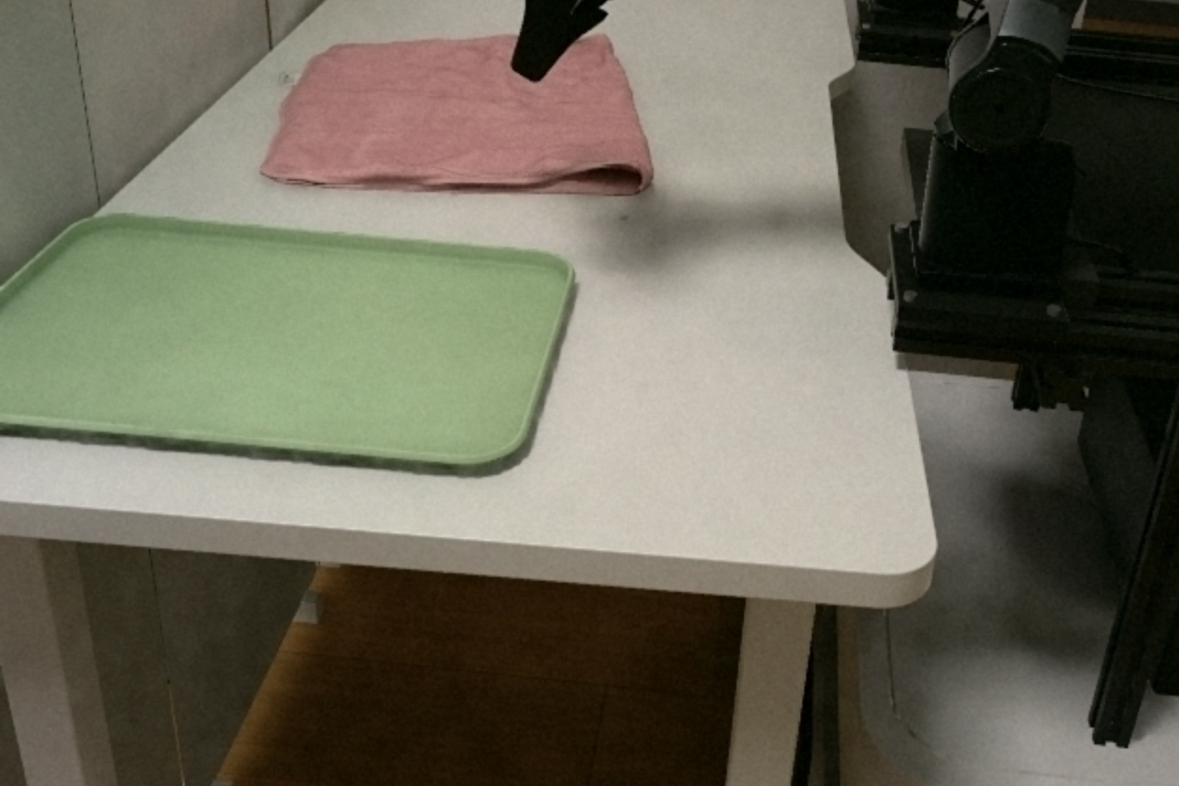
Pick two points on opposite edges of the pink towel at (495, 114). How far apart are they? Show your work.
True span ~ 32.8 cm
Opposite edges: (278, 114), (638, 114)
Span in the image = 638 - 278 = 360 px
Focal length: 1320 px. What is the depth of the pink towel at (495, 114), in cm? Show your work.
Distance from the camera = focal length * true span / span in the image = 1320 * 32.8 / 360 = 120.3 cm
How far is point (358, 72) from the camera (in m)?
1.305
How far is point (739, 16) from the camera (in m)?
1.613
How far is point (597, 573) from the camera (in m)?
0.721
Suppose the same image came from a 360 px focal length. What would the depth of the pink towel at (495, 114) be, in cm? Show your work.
Distance from the camera = focal length * true span / span in the image = 360 * 32.8 / 360 = 32.8 cm
